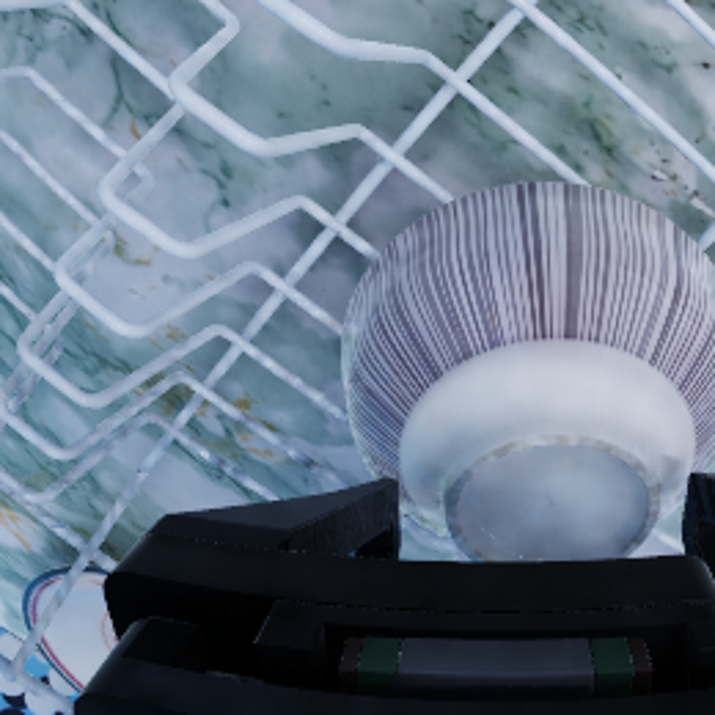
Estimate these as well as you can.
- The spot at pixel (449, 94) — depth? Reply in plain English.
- The camera is 160 mm from the spot at pixel (449, 94).
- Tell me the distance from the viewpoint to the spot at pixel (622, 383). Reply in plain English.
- The spot at pixel (622, 383) sits about 139 mm away.
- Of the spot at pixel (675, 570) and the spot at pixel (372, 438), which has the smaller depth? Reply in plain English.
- The closer one is the spot at pixel (675, 570).
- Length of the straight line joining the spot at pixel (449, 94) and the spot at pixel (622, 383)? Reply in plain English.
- Roughly 81 mm.
